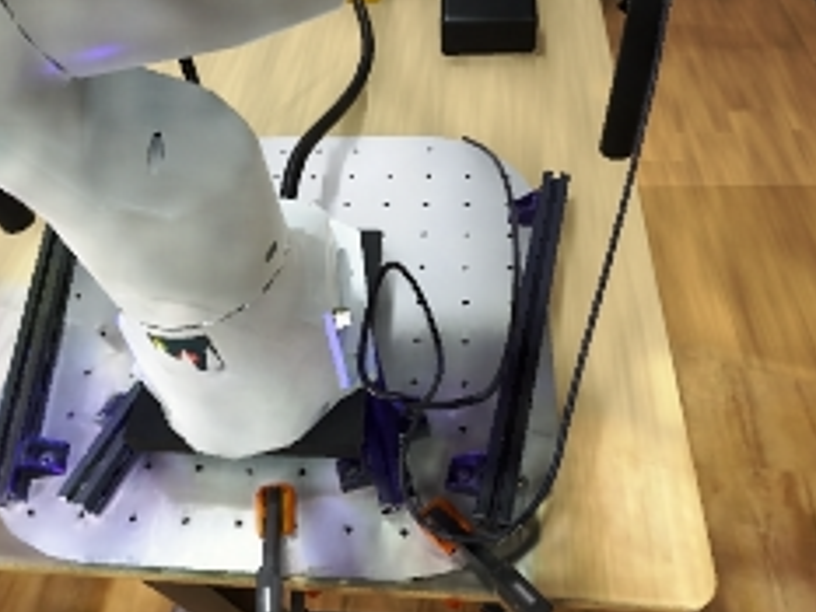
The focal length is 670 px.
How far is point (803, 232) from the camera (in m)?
1.64
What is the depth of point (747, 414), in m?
1.37
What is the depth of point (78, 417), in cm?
54.6
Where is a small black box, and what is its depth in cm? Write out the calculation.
Location: (506, 22)
Opposite edges: (442, 10), (539, 10)
Apparent size = 539 − 442 = 97 px
True size ≈ 11.3 cm
Distance from the camera = focal length × true size / apparent size = 670 × 11.3 / 97 = 78.1 cm
